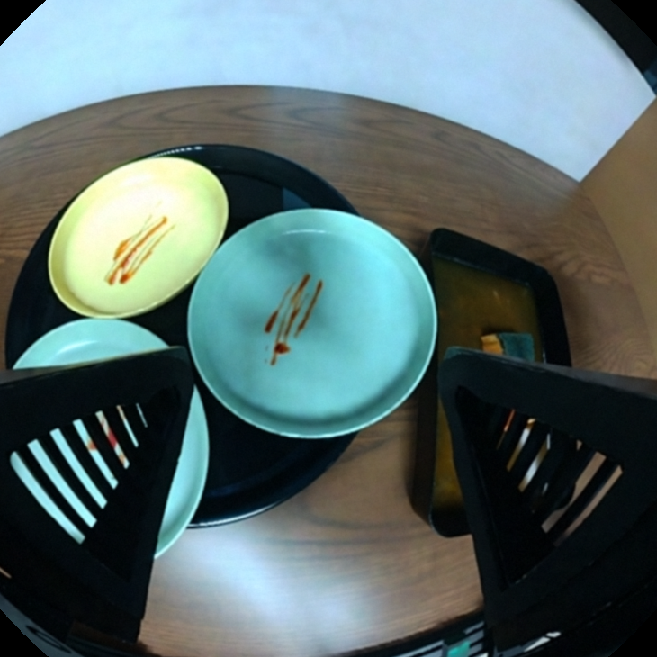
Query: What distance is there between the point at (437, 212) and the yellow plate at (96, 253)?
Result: about 0.378 m
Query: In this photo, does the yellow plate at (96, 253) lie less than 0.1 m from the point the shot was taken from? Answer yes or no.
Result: no
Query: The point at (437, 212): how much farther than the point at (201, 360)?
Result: about 0.133 m
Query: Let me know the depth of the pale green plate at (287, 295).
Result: about 0.234 m
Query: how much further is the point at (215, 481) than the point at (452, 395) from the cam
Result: about 0.113 m
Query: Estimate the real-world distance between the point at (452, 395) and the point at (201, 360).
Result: about 0.175 m
